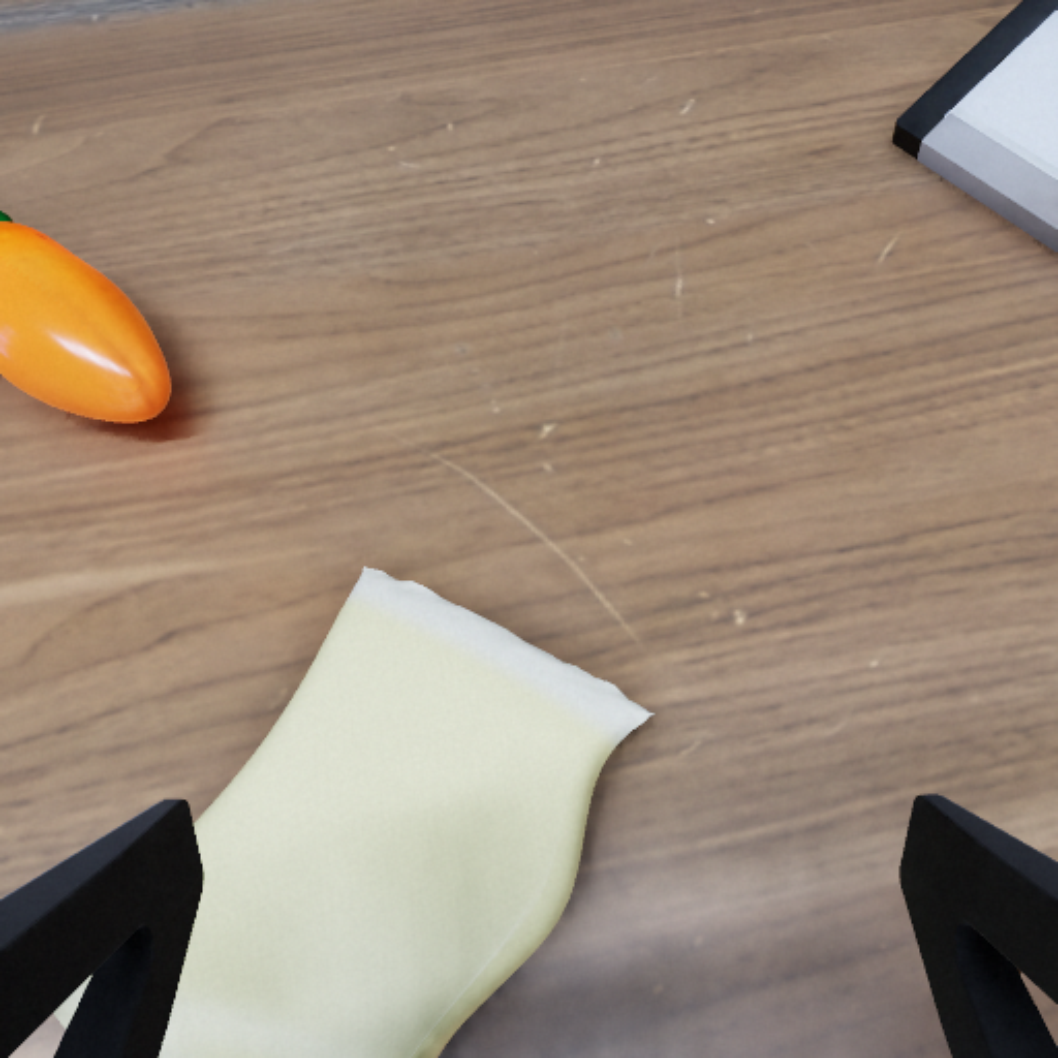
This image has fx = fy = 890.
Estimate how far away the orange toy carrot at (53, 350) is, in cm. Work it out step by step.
True span ≈ 3.7 cm
Edges: (25, 392), (105, 277)
Apparent span = √((105 - 25)² + (392 - 277)²) = 140 px
Depth = focal length · true span / apparent span = 890 · 3.7 / 140 = 23.5 cm
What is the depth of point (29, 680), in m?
0.22
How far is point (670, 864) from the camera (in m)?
0.20
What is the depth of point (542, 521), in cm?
23.7
